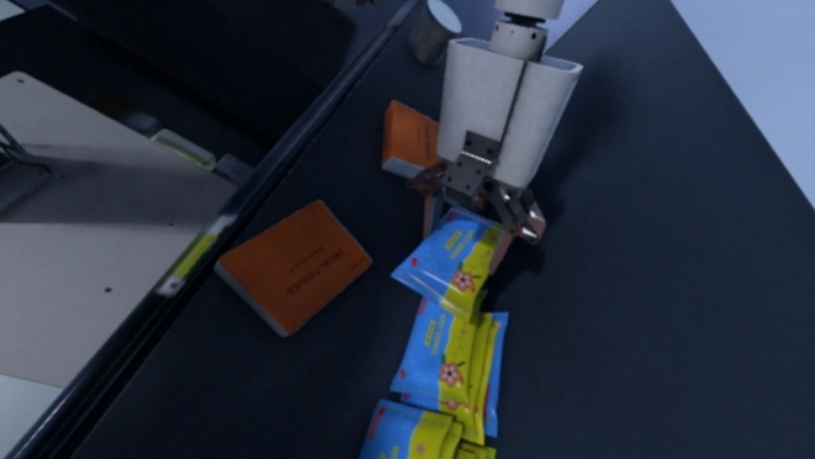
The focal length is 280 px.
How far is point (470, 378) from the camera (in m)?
0.29
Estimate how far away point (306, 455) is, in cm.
24.7
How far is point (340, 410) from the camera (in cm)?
27.4
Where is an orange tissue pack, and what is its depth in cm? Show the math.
Location: (310, 263)
Edge pixels: (264, 232), (327, 303)
Apparent span = sqrt((327 - 264)^2 + (303 - 232)^2) = 95 px
True span ≈ 8.7 cm
Depth = focal length * true span / apparent span = 280 * 8.7 / 95 = 25.6 cm
